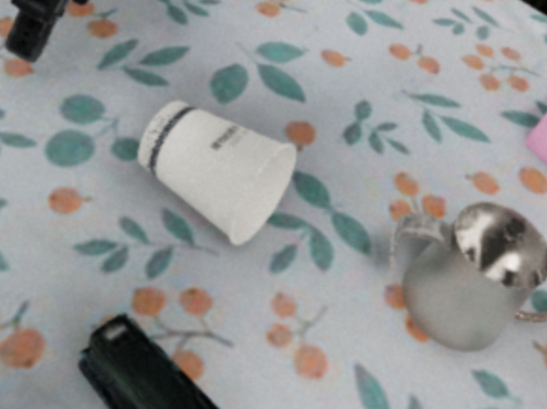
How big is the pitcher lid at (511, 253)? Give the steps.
Actual span: about 6.4 cm
Edges: (465, 207), (541, 283)
Span in pixels = sqrt((541 - 465)^2 + (283 - 207)^2) = 107 px
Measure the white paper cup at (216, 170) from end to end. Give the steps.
Actual span: about 10.7 cm
Edges: (143, 134), (278, 201)
Span in pixels = sqrt((278 - 143)^2 + (201 - 134)^2) = 151 px
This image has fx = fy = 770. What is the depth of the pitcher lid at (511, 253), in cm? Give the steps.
Depth = focal length * actual span / span in pixels = 770 * 6.4 / 107 = 46.1 cm
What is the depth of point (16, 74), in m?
0.57
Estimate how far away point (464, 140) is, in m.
0.65
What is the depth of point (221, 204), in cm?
48.1
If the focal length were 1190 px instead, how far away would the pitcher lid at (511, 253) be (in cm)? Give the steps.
Depth = focal length * actual span / span in pixels = 1190 * 6.4 / 107 = 71.2 cm
